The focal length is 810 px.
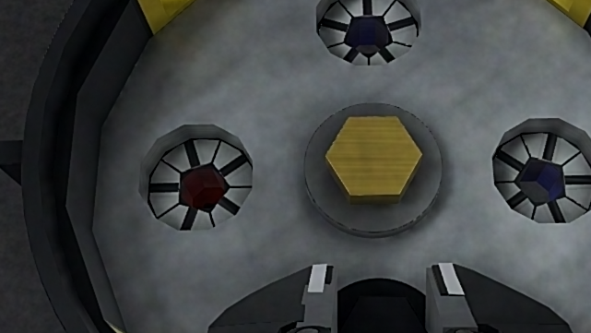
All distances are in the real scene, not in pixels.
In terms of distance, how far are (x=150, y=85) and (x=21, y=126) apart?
0.16m

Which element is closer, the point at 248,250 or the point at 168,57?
the point at 248,250

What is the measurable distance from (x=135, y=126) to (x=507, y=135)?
0.10m

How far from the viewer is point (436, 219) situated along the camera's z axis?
195 mm

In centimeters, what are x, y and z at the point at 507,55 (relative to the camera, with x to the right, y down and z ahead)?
(5.6, -2.9, 21.0)

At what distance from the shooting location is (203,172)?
217mm

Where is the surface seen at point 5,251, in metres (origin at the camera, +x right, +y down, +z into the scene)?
(-0.116, 0.034, 0.334)

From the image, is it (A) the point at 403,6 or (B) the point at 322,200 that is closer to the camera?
(B) the point at 322,200

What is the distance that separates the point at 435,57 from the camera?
0.692 ft

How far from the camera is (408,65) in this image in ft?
0.69

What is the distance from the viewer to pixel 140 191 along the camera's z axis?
0.674ft

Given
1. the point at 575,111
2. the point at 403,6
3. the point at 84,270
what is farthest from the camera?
the point at 403,6

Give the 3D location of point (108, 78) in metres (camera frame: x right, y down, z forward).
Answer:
(-0.046, -0.022, 0.204)

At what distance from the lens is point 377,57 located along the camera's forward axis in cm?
22.2

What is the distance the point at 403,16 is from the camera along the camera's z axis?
226mm

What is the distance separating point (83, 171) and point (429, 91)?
8.8 cm

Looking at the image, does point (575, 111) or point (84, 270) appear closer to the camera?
point (84, 270)

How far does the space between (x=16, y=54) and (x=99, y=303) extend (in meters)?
0.22

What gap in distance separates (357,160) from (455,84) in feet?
0.12

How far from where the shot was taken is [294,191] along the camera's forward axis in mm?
200

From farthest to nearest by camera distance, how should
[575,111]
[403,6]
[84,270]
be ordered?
[403,6]
[575,111]
[84,270]

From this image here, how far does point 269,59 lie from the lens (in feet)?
0.70

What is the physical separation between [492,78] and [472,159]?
23mm
